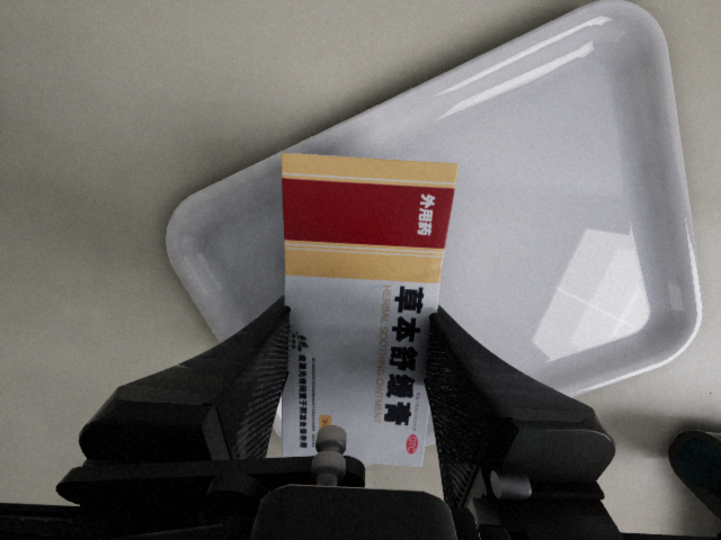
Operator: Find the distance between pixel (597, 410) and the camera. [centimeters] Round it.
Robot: 19 centimetres
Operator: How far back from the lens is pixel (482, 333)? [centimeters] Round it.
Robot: 17 centimetres
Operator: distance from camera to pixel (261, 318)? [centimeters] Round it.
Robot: 10 centimetres
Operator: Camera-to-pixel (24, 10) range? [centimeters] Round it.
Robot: 14 centimetres
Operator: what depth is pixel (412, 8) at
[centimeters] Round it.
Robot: 14 centimetres
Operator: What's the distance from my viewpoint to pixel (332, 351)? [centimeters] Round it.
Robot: 11 centimetres
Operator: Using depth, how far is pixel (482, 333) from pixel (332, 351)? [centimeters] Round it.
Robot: 11 centimetres
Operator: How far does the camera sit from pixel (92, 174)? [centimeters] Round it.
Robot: 16 centimetres
